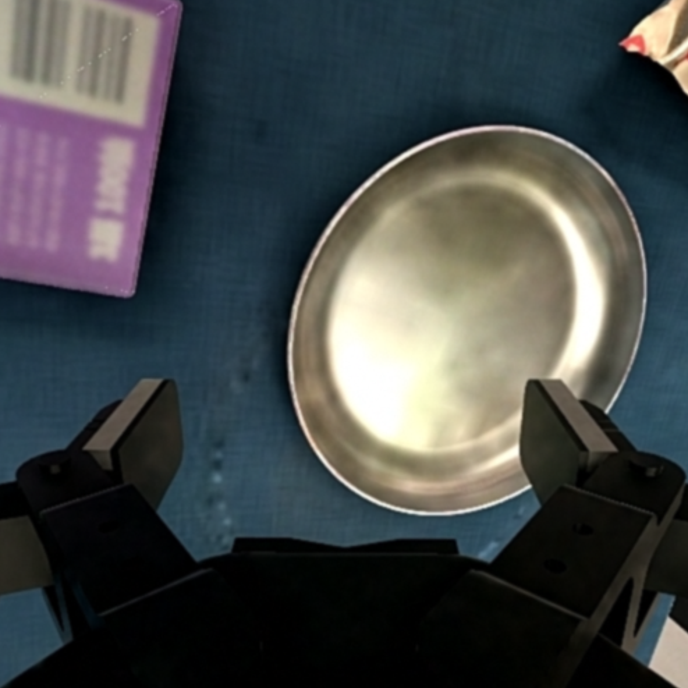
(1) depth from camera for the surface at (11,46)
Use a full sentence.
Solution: Measured from the camera, the surface at (11,46) is 0.135 metres away.
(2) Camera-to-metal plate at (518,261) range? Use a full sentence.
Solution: The metal plate at (518,261) appears at a camera distance of 0.231 metres.
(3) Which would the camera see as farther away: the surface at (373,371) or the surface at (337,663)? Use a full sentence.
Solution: Measured from the camera, the farther of the surface at (373,371) and the surface at (337,663) is the surface at (373,371).
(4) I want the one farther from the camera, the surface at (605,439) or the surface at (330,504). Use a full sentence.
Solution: Of the surface at (605,439) and the surface at (330,504), the one farther from the camera is the surface at (330,504).
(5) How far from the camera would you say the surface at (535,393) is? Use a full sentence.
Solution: In this image, the depth of the surface at (535,393) is roughly 0.137 metres.
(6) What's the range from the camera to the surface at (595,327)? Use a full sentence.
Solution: The z-distance from the camera to the surface at (595,327) is 0.248 metres.
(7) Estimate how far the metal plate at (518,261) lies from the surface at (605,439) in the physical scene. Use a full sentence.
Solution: The 3D distance between the surface at (605,439) and the metal plate at (518,261) comes to 0.127 metres.
